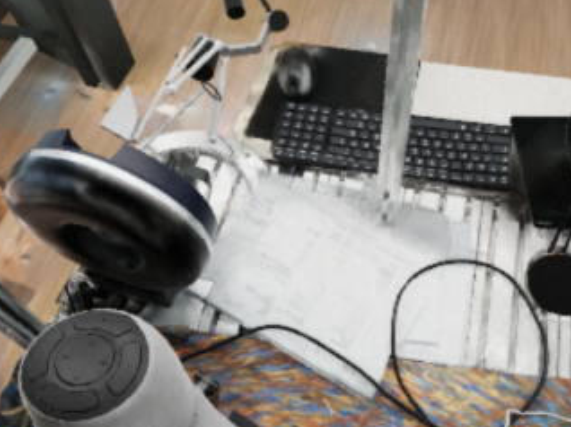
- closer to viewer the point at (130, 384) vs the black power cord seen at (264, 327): the point at (130, 384)
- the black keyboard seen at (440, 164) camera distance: 91 cm
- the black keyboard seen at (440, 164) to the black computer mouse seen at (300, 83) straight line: 28 cm
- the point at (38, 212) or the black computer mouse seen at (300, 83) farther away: the black computer mouse seen at (300, 83)
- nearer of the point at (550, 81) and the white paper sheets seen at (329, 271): the white paper sheets seen at (329, 271)
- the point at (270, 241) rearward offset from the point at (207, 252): 14 cm
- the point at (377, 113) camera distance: 98 cm
